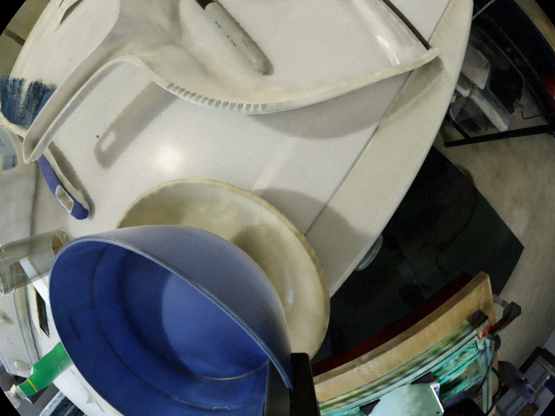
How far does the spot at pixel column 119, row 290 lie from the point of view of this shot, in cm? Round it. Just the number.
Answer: 10
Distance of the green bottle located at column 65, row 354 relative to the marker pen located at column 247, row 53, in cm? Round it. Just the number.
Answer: 69
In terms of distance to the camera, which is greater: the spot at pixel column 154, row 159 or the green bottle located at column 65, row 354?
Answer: green bottle located at column 65, row 354
